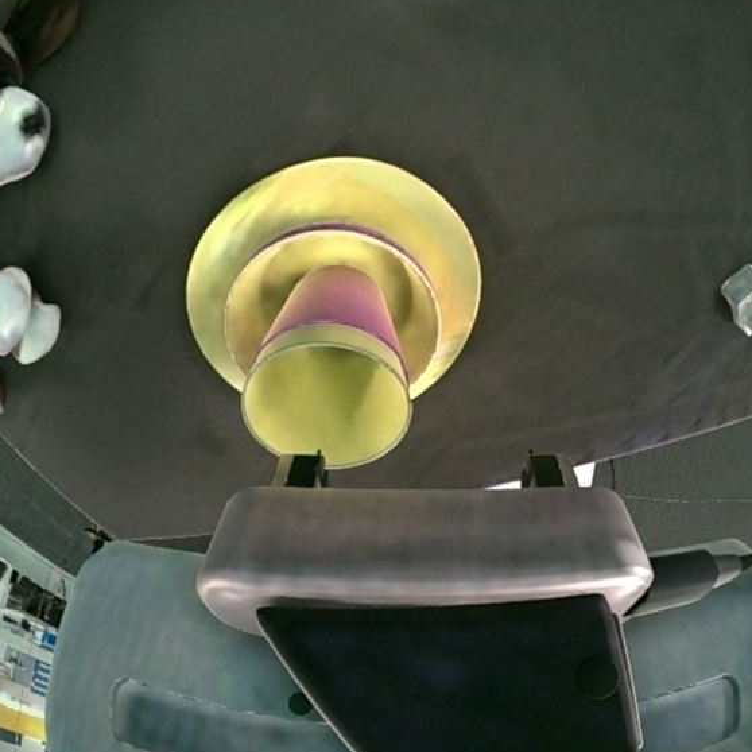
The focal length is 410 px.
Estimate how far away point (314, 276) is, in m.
0.210
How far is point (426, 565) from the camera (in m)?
0.065
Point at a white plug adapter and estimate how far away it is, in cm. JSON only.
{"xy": [748, 305], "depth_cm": 25.9}
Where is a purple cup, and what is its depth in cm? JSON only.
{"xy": [342, 303], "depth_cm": 17.8}
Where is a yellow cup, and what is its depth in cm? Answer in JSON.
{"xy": [352, 378], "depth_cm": 23.9}
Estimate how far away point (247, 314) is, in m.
0.221
